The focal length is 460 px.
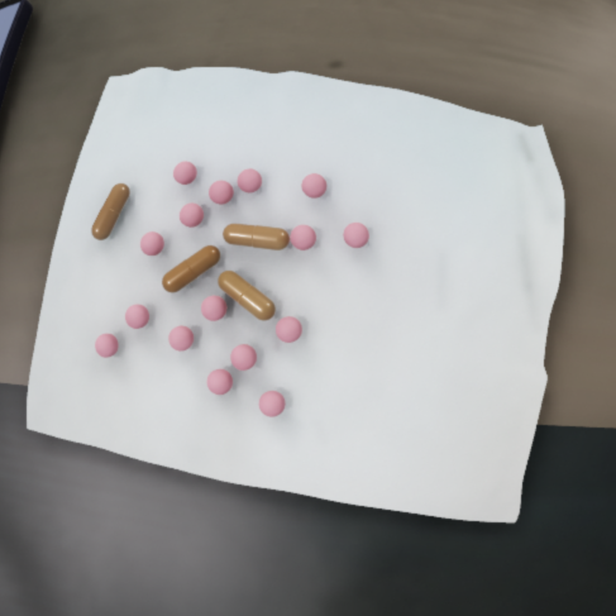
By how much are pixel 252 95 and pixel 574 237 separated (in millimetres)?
124

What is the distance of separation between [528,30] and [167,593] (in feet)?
0.856

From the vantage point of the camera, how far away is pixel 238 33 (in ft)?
0.530

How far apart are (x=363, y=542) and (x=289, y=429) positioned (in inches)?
1.76

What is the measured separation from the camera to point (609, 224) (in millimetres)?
143

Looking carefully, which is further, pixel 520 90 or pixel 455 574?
pixel 520 90

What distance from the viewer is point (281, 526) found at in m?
0.136

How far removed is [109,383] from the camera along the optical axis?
143 millimetres

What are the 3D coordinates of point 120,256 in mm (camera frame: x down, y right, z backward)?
(-19, -64, -149)

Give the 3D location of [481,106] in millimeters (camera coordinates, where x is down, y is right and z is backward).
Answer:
(-76, 62, -151)

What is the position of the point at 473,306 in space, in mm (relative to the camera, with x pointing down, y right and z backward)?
(-1, 52, -139)

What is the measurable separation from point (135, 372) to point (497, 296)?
120 millimetres

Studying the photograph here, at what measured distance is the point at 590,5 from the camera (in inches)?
6.19

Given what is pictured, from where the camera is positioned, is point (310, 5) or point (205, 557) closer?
point (205, 557)

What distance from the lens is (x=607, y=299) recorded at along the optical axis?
0.139m

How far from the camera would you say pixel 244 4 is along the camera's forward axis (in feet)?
0.537

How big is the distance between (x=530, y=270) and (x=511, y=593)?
0.113 metres

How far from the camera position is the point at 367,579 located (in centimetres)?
13.2

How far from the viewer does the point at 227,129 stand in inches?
6.00

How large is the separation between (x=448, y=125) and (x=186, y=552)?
0.564 feet
